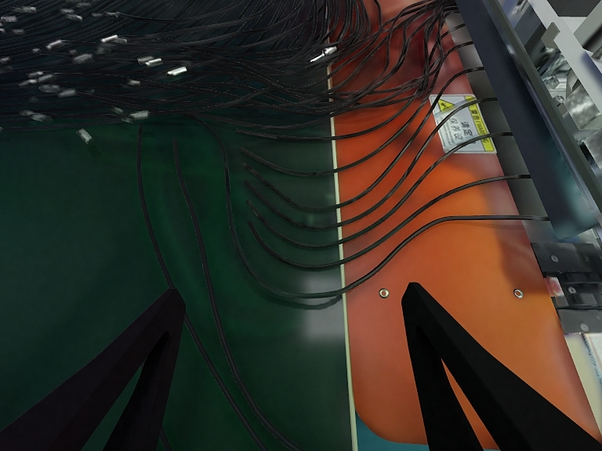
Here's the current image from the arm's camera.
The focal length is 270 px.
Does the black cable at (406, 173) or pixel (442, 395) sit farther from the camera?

The black cable at (406, 173).

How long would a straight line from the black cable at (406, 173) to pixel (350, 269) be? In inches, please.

4.0 in.

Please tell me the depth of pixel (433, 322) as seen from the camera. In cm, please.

8.5 cm.

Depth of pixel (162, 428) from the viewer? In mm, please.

163 mm.

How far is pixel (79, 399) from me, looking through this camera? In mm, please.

63 mm.

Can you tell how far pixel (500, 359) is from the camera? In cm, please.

18.2 cm.

